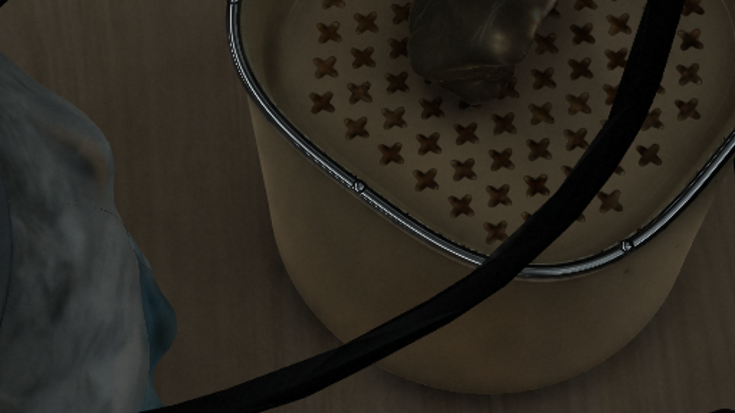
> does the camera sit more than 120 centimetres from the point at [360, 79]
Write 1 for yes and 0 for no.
0
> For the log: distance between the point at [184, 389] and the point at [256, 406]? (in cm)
36.5
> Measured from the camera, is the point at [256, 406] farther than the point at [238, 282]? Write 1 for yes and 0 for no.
0
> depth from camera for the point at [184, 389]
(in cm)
85.7
